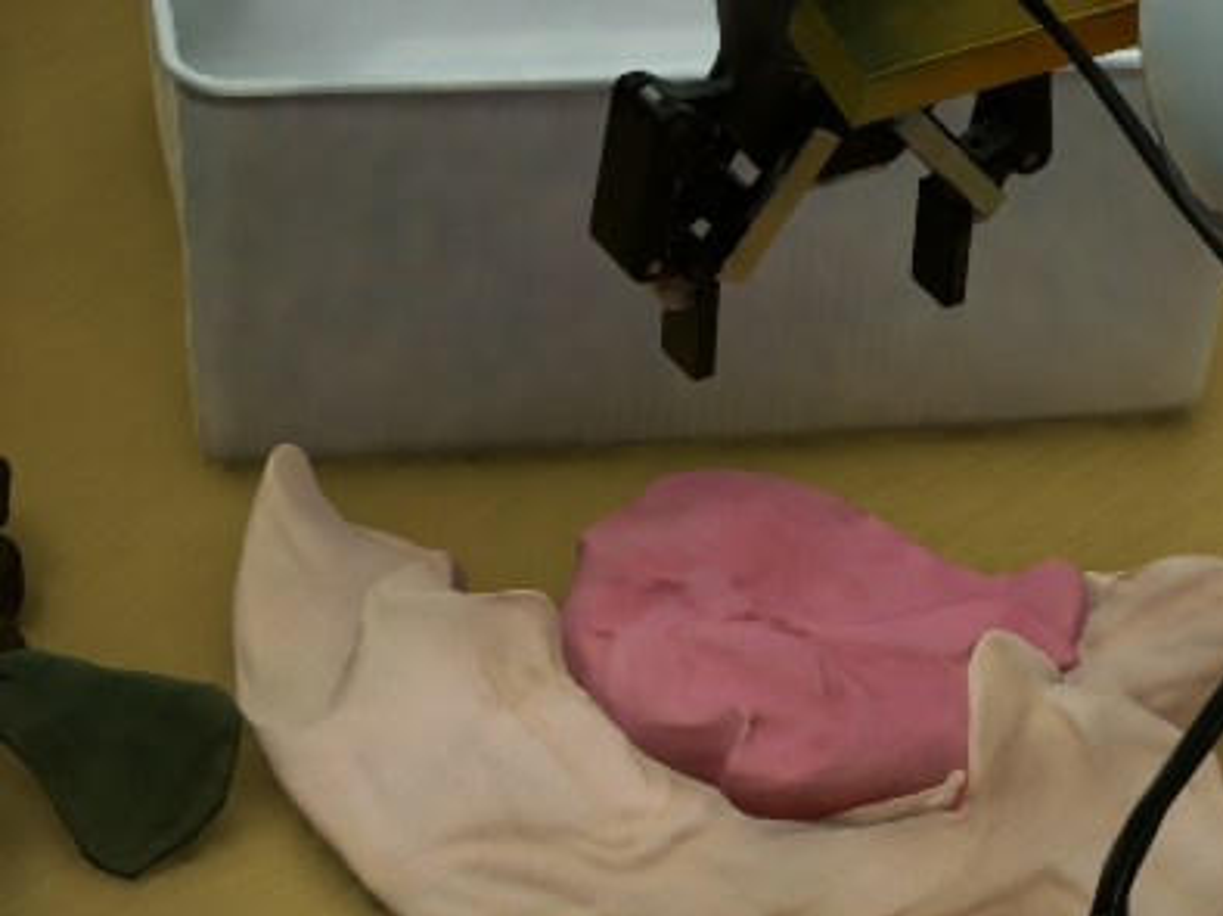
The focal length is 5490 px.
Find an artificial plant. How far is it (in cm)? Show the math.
Position in the image: (159, 743)
Edges: (12, 750), (226, 792)
Apparent size = √((226 − 12)² + (792 − 750)²) = 218 px
True size ≈ 6.8 cm
Depth = focal length × true size ÷ apparent size = 5490 × 6.8 ÷ 218 = 171.2 cm
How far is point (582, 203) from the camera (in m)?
1.840
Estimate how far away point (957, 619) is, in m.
1.754
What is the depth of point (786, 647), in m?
1.723
